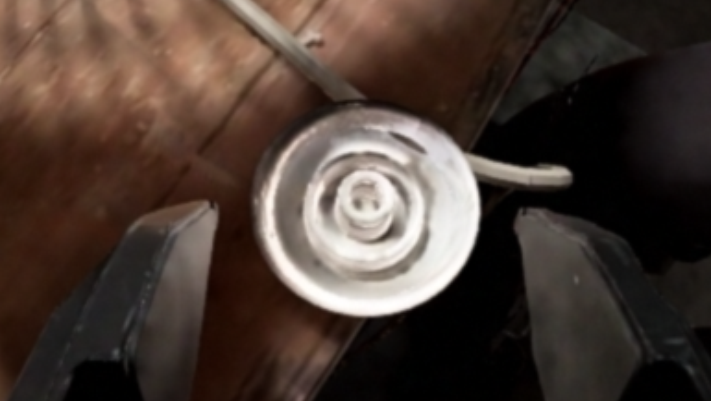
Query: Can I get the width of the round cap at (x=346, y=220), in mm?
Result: Something like 46 millimetres.
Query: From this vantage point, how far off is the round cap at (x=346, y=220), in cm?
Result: The camera is 11.7 centimetres from the round cap at (x=346, y=220).
